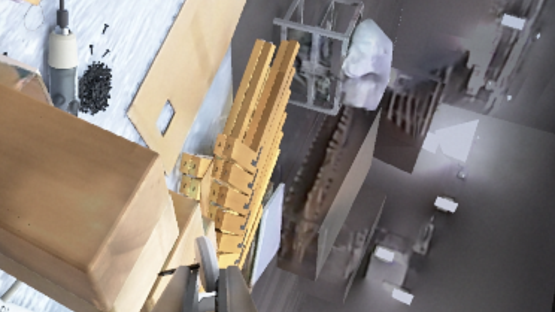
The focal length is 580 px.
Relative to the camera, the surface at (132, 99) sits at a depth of 114.9 cm.
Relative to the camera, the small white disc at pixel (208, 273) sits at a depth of 16.7 cm.
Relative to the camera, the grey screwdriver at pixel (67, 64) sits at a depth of 84.2 cm.
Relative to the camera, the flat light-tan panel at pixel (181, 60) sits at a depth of 129.6 cm.
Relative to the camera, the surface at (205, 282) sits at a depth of 16.9 cm.
